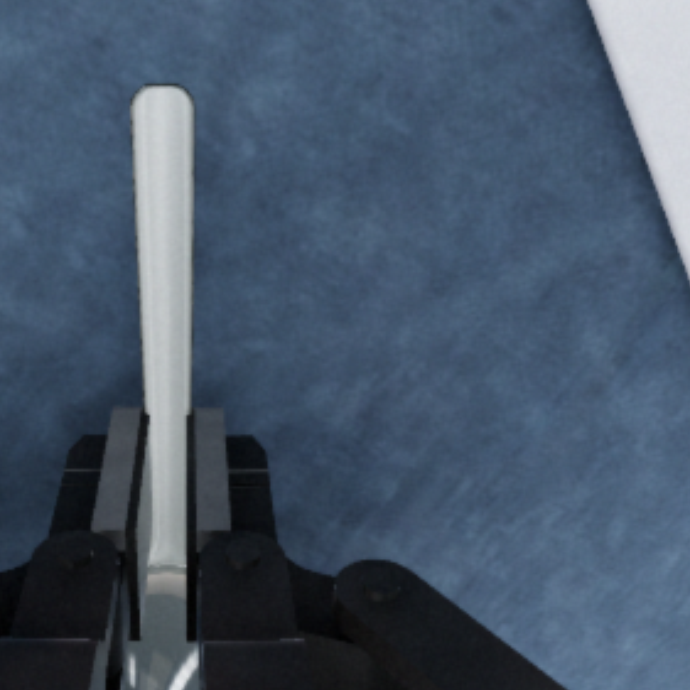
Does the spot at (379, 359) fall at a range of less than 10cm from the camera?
nope

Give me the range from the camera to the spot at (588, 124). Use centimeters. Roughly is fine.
20cm

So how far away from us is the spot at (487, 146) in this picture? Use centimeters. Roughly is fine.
19cm

